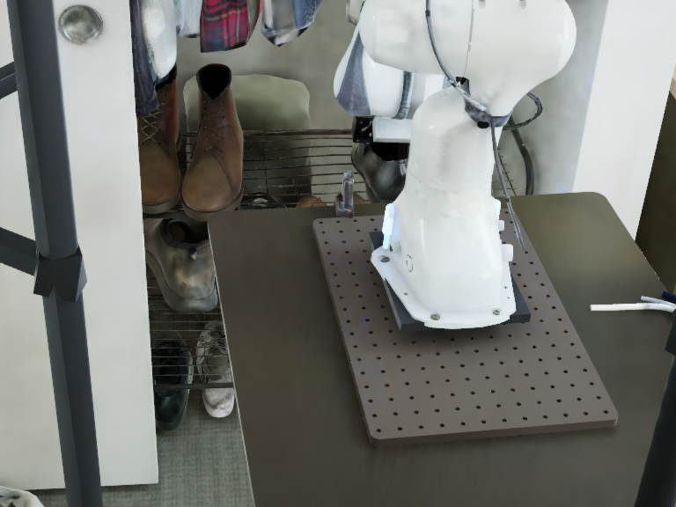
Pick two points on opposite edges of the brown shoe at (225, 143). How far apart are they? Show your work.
True size ≈ 9.5 cm
Edge pixels: (194, 140), (243, 146)
Size in pixels = √((243 - 194)² + (146 - 140)²) = 49 px
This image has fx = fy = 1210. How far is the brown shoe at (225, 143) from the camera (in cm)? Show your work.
Distance from the camera = focal length · true size / size in pixels = 1210 · 9.5 / 49 = 234.6 cm
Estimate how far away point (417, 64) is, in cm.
142.3
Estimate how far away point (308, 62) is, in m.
2.606
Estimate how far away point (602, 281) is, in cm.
168.6
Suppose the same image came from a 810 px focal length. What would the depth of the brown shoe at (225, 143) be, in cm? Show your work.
Distance from the camera = focal length · true size / size in pixels = 810 · 9.5 / 49 = 157.0 cm
